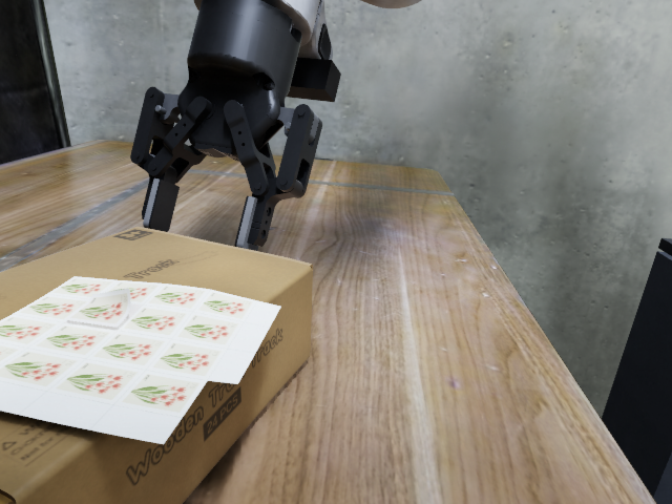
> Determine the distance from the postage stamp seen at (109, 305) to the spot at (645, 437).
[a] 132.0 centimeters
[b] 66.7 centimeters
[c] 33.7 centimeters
[b] 66.7 centimeters
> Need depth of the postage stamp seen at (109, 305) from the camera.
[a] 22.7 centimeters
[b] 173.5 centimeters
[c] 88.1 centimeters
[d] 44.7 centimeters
[a] 22.7 centimeters
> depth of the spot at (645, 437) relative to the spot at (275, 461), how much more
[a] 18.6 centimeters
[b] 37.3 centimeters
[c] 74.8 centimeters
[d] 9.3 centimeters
[b] 37.3 centimeters
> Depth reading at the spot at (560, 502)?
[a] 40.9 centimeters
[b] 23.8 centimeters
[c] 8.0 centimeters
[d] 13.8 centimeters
[b] 23.8 centimeters
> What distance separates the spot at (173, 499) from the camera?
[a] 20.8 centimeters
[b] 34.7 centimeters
[a] 20.8 centimeters
